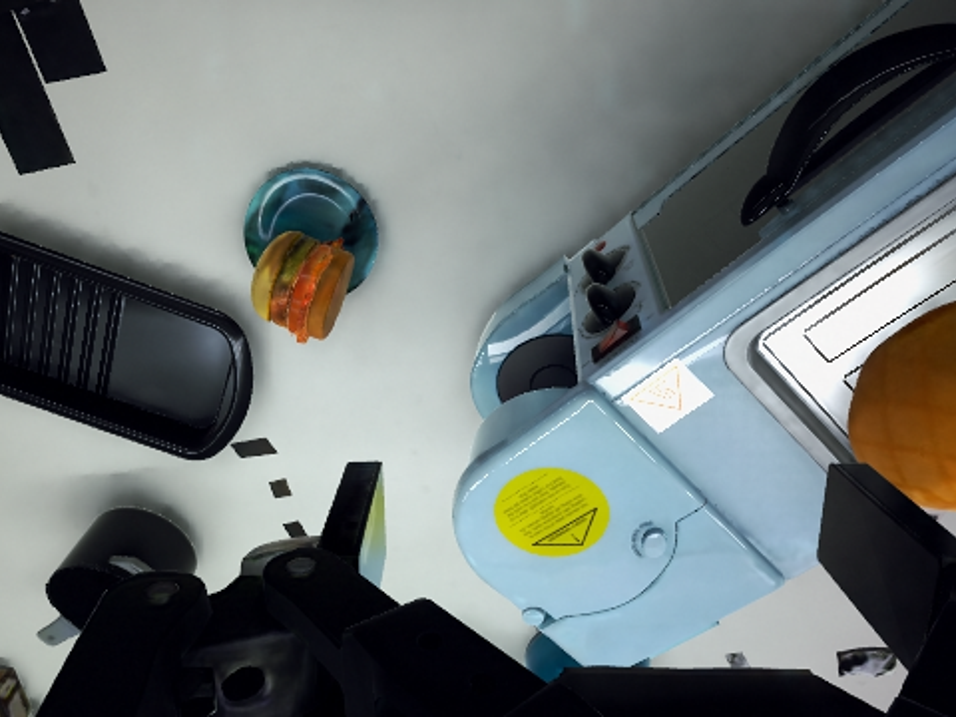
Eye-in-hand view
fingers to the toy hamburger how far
roughly 40.6 centimeters

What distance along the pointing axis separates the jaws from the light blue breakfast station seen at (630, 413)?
That'd be 24.2 centimeters.

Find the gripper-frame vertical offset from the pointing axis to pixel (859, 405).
The TCP, moving up or down in the gripper's own frame to center on pixel (859, 405), needs to go 5.4 centimeters down.

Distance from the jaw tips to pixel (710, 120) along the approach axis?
Still 41.2 centimeters.

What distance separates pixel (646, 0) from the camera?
Approximately 50.7 centimeters.

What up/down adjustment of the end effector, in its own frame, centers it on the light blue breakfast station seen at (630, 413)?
The TCP, moving up or down in the end effector's frame to center on the light blue breakfast station seen at (630, 413), needs to go 7.6 centimeters down.

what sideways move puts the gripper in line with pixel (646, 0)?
8.9 centimeters to the right to line up with pixel (646, 0).

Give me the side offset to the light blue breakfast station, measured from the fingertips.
That's 6.3 centimeters to the right.

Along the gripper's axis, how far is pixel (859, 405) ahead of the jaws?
Pixel (859, 405) is 19.9 centimeters ahead.

